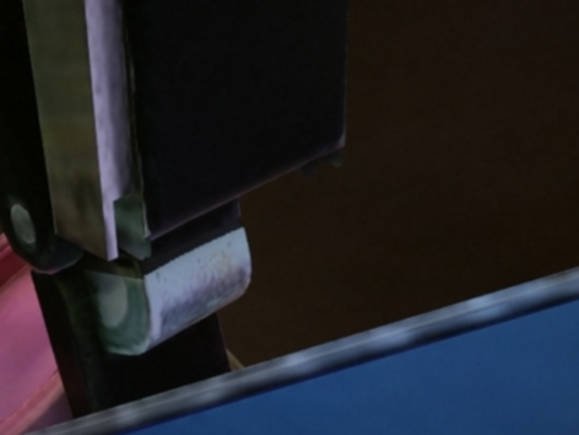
Query: The spot at pixel (363, 385): less than 4 cm from camera? True or false?
Result: False
Query: Let me know the depth of the spot at pixel (250, 92). Round it. Reply in plain English.
Result: 9 cm.
Query: Can you tell me which is farther away, the spot at pixel (75, 377) or the spot at pixel (102, 16)? Reply in plain English.
Result: The spot at pixel (75, 377), it's more distant.
